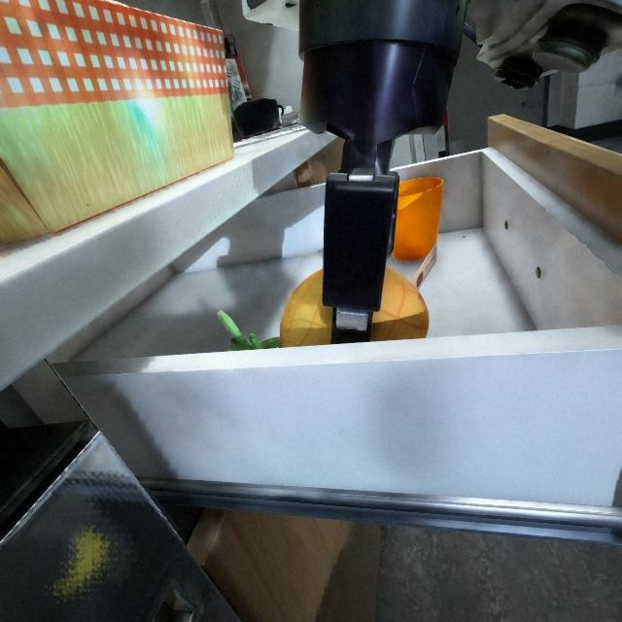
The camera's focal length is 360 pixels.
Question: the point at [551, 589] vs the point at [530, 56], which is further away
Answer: The point at [551, 589]

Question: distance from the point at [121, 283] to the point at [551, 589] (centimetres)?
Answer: 94.1 centimeters

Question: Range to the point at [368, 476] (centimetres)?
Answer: 17.9 centimeters

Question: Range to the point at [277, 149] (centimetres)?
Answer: 35.5 centimeters

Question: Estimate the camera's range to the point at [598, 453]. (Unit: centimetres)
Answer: 14.0 centimeters

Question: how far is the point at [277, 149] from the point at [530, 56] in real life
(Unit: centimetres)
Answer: 22.8 centimeters

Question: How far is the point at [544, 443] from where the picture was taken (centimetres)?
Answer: 14.3 centimeters

